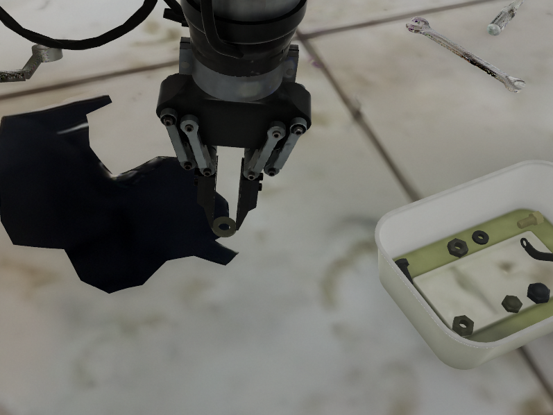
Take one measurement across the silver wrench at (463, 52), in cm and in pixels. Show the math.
Real size ~ 11.8 cm
Opposite edges: (417, 25), (516, 84)
Size in the image = sqrt((516 - 417)**2 + (84 - 25)**2) = 115 px
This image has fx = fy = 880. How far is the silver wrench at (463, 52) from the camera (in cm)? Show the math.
Depth = focal length * real size / size in the image = 880 * 11.8 / 115 = 90.3 cm
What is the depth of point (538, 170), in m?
0.71
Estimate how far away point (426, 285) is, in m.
0.67
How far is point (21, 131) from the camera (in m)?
0.77
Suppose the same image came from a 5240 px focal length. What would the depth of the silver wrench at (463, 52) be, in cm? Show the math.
Depth = focal length * real size / size in the image = 5240 * 11.8 / 115 = 537.7 cm
